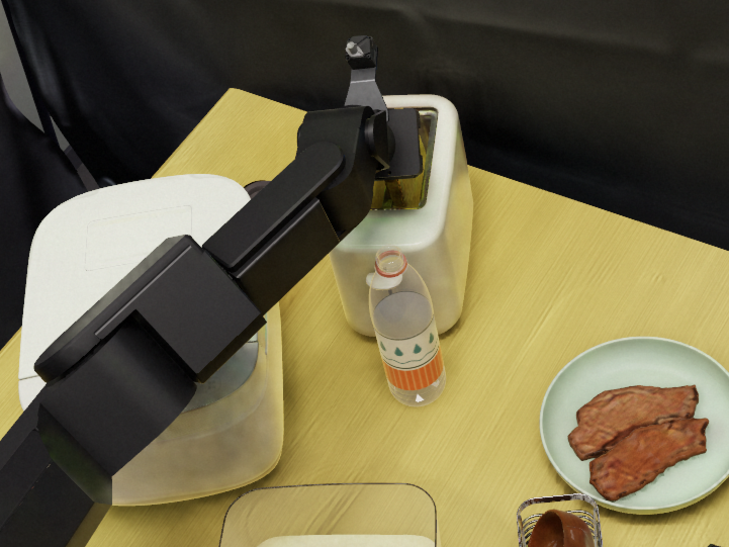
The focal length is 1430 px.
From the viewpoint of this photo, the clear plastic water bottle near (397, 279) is 1.4 metres away.
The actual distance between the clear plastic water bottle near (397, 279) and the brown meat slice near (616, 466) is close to 0.3 metres.
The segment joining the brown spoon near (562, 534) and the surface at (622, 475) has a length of 0.1 metres.
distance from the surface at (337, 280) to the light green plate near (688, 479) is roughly 0.4 metres
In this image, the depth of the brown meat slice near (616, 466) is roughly 1.4 metres.
